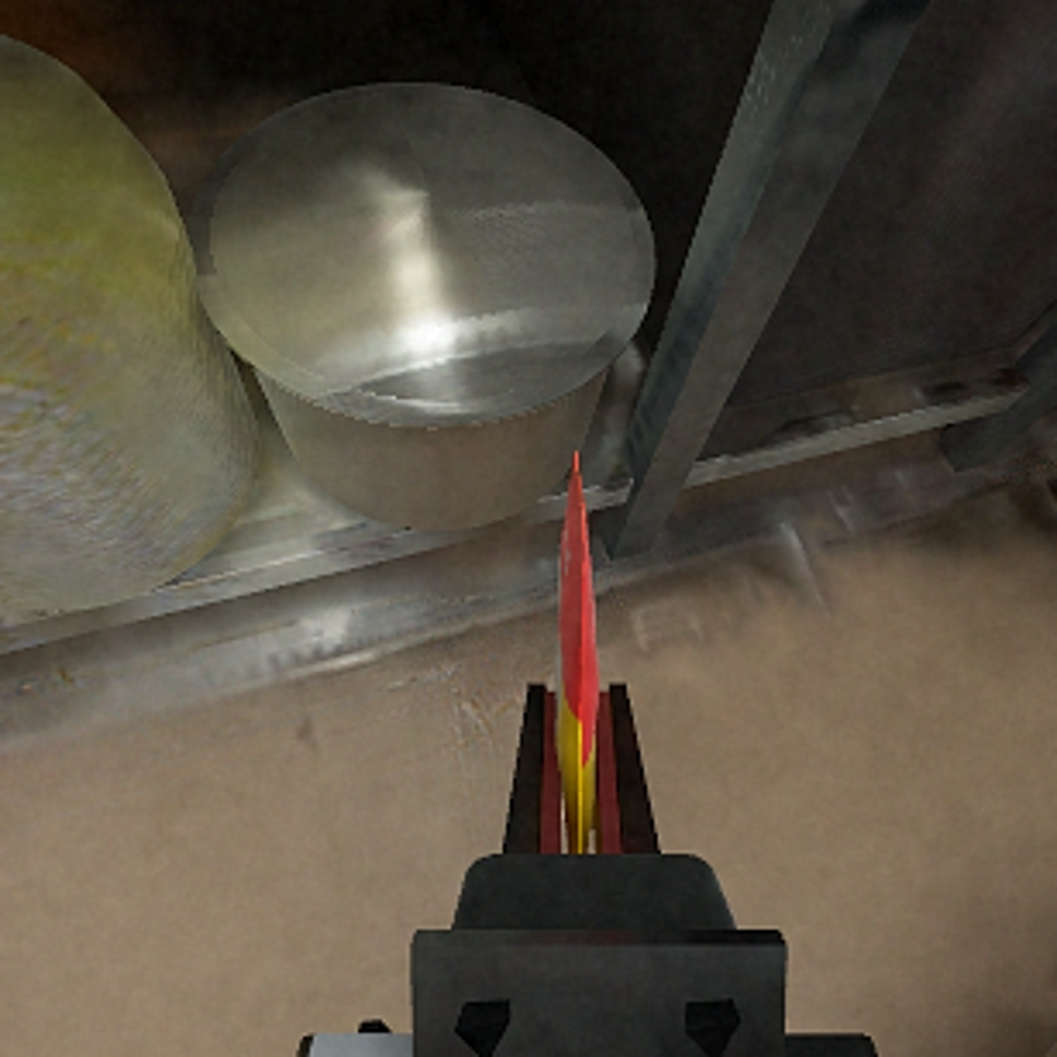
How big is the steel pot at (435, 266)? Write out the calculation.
True size ≈ 24.5 cm
Opposite edges: (196, 192), (601, 384)
Size in pixels = sqrt((601 - 196)^2 + (384 - 192)^2) = 448 px
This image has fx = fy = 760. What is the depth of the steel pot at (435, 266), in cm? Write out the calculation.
Distance = focal length * true size / size in pixels = 760 * 24.5 / 448 = 41.6 cm
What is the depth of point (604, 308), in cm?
41.0
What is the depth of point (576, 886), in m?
0.07
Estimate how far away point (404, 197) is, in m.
0.40
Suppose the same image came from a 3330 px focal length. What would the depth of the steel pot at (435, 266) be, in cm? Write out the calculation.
Distance = focal length * true size / size in pixels = 3330 * 24.5 / 448 = 182.1 cm
